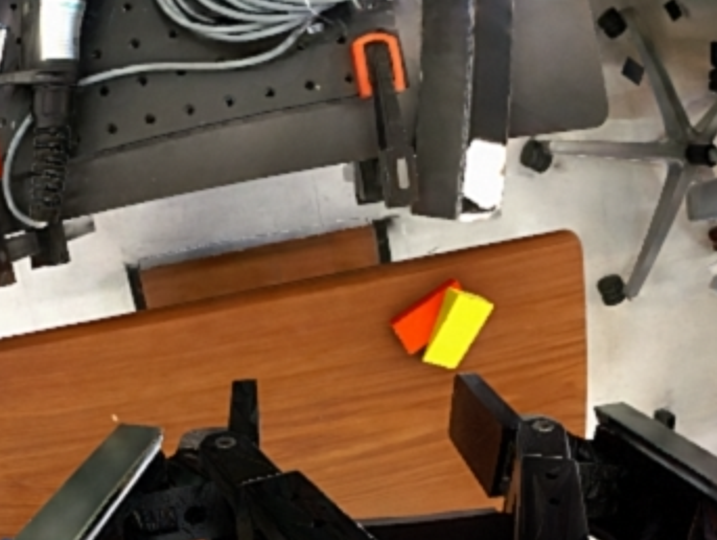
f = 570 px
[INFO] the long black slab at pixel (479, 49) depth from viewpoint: 34.8 centimeters
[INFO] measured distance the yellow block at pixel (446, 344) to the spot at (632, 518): 30.5 centimeters
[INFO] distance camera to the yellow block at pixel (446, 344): 42.4 centimeters
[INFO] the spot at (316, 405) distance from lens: 44.3 centimeters
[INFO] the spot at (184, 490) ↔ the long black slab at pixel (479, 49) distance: 32.8 centimeters
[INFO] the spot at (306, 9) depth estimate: 28.7 centimeters
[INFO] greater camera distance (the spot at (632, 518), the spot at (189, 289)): The spot at (189, 289)
